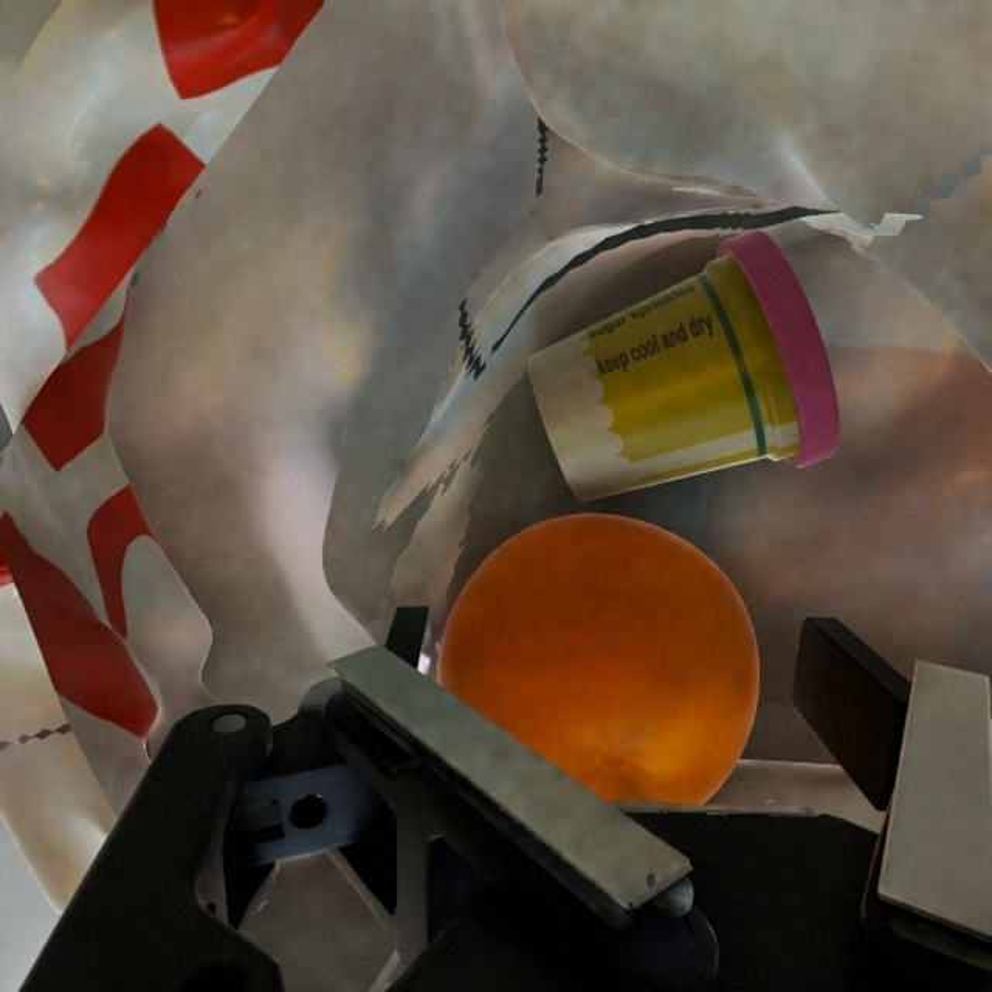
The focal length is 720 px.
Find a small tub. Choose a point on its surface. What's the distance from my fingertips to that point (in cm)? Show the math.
Where the fingertips would meet: at (606, 628), depth ≈ 17.0 cm
Small tub: at (623, 383), depth ≈ 14.7 cm
Forward = object depth − fingertip depth = 14.7 − 17.0 = -2.3 cm
Right of the fingertips ≈ 0.0 cm
Down from the fingertips ≈ -5.4 cm
Distance = √(forward² + right² + down²) = √((-2.3)² + 0.0² + (-5.4)²) = 5.9 cm
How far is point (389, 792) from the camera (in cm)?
9.4
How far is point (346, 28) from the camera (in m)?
0.169
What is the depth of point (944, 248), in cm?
10.6
